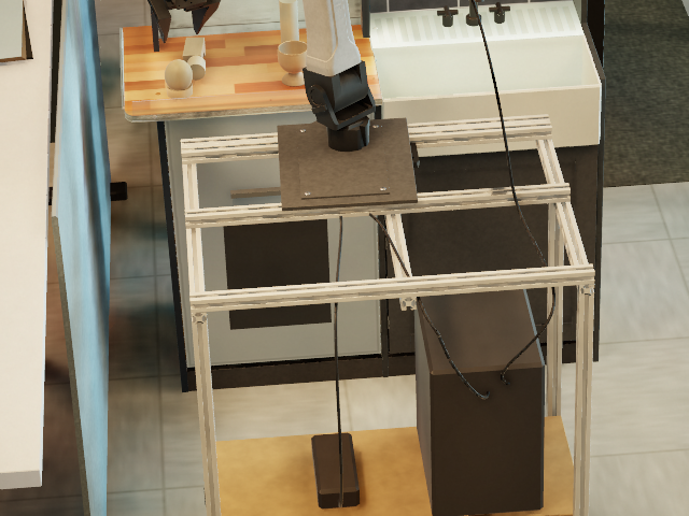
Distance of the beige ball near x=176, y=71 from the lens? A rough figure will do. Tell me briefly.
Roughly 13 feet.
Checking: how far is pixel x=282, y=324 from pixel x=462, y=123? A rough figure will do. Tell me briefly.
It comes to 2 feet.
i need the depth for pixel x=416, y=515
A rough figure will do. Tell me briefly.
Somewhere near 12 feet.
